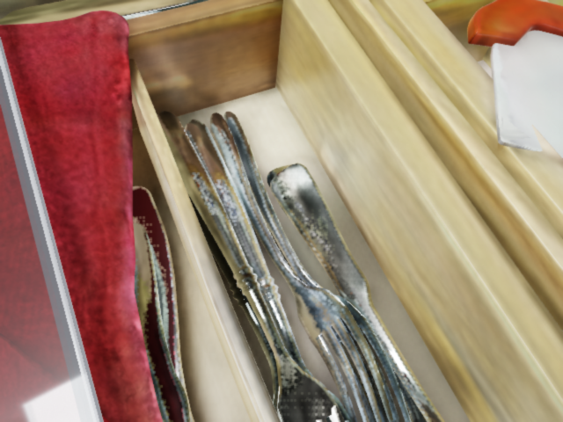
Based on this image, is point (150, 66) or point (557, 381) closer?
point (557, 381)

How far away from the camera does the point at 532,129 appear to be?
6.15 inches

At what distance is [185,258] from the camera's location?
19.1cm

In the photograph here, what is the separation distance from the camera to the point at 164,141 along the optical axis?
167mm

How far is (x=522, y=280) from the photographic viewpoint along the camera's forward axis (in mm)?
137

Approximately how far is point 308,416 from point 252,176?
92 mm

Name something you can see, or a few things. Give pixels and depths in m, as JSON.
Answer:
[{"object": "small fork", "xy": [325, 316], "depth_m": 0.174}]

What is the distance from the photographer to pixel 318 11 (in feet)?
0.600

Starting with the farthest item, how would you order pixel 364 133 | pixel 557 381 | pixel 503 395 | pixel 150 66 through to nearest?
pixel 150 66 → pixel 364 133 → pixel 503 395 → pixel 557 381

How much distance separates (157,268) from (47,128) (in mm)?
59

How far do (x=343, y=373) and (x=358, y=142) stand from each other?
81 millimetres

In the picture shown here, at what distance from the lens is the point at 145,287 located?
0.169 m

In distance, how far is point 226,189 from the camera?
0.639ft

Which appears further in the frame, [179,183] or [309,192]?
[309,192]

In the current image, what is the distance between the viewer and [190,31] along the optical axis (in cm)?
18.7

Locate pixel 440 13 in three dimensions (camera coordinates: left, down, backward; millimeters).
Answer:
(-64, -80, -202)

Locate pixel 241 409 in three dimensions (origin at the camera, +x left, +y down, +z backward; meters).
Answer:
(0.013, 0.066, -0.166)

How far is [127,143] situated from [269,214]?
2.27 inches
